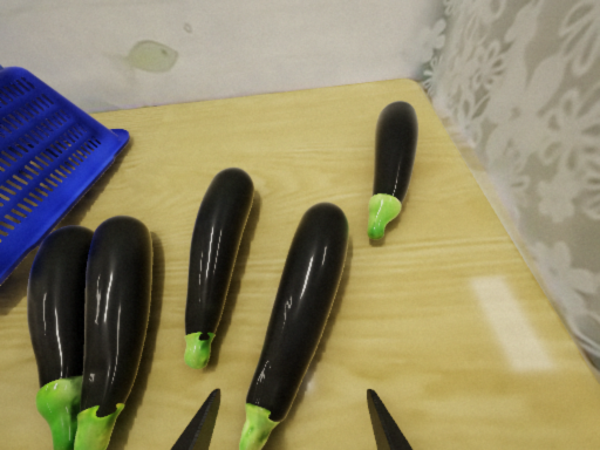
the blue plastic basket at pixel <18, 101> z distance from camera	22.6 centimetres
viewer distance to the dark purple eggplant at pixel <295, 322>	13.2 centimetres
depth of the spot at <266, 308>	17.2 centimetres
depth reading for the spot at <292, 231>	20.7 centimetres
the spot at <165, 188> depth from viewpoint	25.9 centimetres
